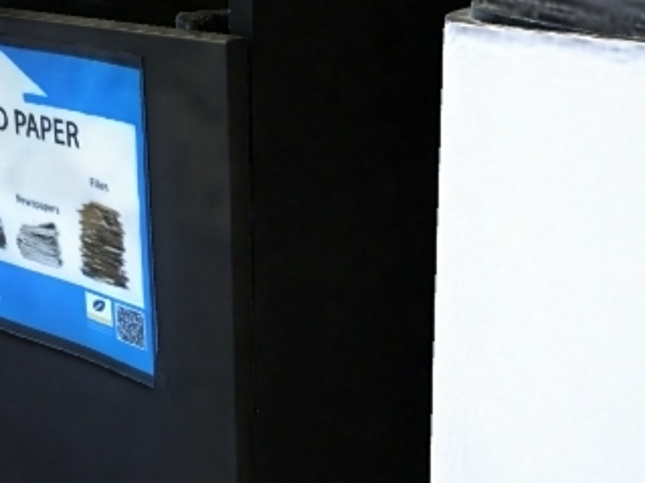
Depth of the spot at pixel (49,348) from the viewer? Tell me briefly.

Around 1027 mm.

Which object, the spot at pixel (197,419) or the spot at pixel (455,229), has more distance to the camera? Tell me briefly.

The spot at pixel (197,419), I'd say.

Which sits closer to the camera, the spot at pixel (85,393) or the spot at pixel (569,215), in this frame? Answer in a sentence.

The spot at pixel (569,215) is in front.

